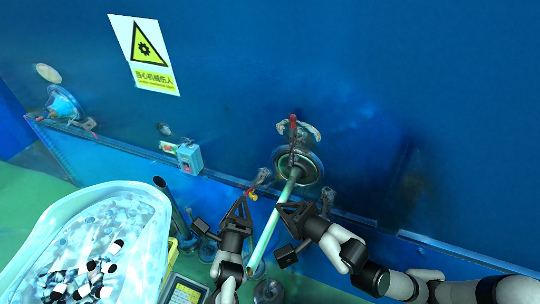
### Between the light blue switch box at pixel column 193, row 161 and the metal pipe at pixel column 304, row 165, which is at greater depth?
The light blue switch box, by depth.

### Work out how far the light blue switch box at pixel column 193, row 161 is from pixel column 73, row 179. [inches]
Around 41.0 in, point to point.

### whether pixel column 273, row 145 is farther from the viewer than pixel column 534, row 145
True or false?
true

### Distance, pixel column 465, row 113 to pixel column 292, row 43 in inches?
13.6 in or so.

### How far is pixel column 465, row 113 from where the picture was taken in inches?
Pixel column 465, row 113 sits about 20.7 in away.

